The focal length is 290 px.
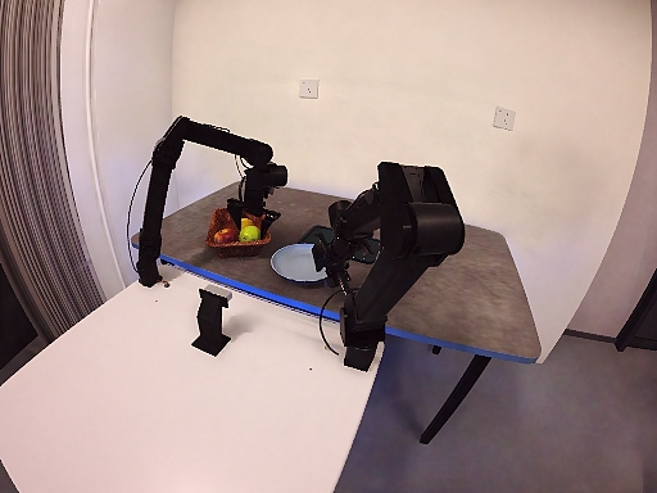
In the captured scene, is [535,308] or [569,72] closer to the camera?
[569,72]

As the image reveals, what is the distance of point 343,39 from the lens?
1071 mm

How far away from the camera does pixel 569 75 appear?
0.786 m

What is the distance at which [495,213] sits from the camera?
3.874 ft

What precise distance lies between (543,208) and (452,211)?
114.3cm

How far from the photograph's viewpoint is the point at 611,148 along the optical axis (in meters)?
0.825

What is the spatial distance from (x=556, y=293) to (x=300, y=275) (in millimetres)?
1339

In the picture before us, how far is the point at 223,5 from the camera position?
1.133m

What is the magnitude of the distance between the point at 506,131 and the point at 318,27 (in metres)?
0.942

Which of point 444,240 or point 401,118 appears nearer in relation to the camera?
point 444,240

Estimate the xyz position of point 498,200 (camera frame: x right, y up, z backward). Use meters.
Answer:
(0.760, 0.204, -1.153)

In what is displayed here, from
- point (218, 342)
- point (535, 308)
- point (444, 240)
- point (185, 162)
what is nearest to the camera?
point (444, 240)

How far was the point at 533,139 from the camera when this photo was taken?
97.9 cm

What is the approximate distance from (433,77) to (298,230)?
0.844 metres

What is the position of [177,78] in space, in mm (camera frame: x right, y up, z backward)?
(-914, 1015, -1418)

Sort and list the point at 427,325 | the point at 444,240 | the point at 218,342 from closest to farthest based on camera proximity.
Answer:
the point at 444,240 → the point at 218,342 → the point at 427,325

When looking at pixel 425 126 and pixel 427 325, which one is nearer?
pixel 427 325

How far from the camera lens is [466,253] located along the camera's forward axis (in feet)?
3.313

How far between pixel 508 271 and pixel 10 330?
264.3 cm

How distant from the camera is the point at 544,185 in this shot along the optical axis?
1038mm

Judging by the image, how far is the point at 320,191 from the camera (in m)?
1.445

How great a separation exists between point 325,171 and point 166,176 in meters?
0.873

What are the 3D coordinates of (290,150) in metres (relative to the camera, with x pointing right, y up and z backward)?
(-0.188, 0.475, -1.400)
